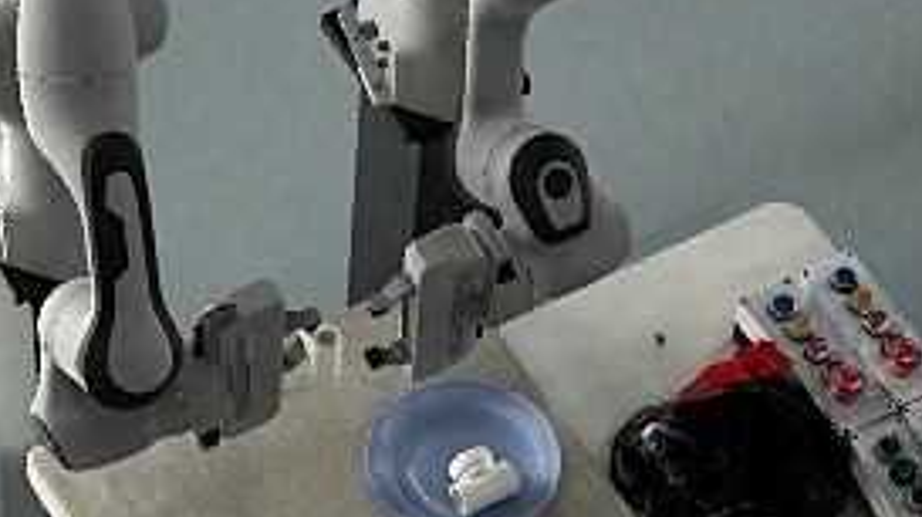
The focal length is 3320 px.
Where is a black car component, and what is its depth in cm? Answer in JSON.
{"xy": [710, 505], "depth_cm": 343.9}
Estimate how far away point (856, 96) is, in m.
4.820
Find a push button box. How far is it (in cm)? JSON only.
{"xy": [896, 359], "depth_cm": 352.4}
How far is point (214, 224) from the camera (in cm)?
460.0
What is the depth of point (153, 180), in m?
4.639
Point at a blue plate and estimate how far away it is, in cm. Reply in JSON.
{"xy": [420, 471], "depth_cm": 344.9}
